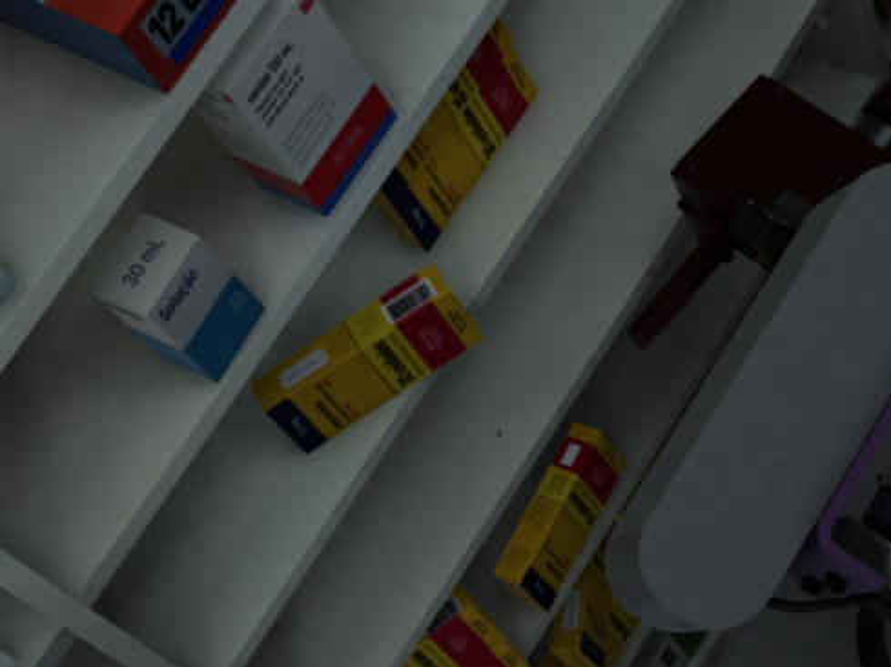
Input: Longest visible extent of the yellow medicine box at pixel (343,354)?
Output: The real-world length of the yellow medicine box at pixel (343,354) comes to approximately 12.0 centimetres.
Input: Say the depth of the yellow medicine box at pixel (343,354).
Output: The distance between the lens and the yellow medicine box at pixel (343,354) is 104.6 centimetres.
